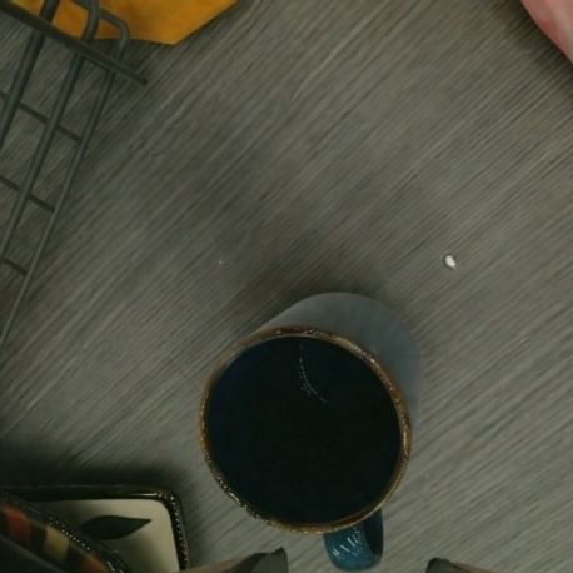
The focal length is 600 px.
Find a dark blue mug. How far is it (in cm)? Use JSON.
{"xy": [305, 423], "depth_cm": 24.0}
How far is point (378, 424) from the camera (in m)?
0.236
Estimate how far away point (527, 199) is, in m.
0.230
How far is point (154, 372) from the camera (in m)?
0.271
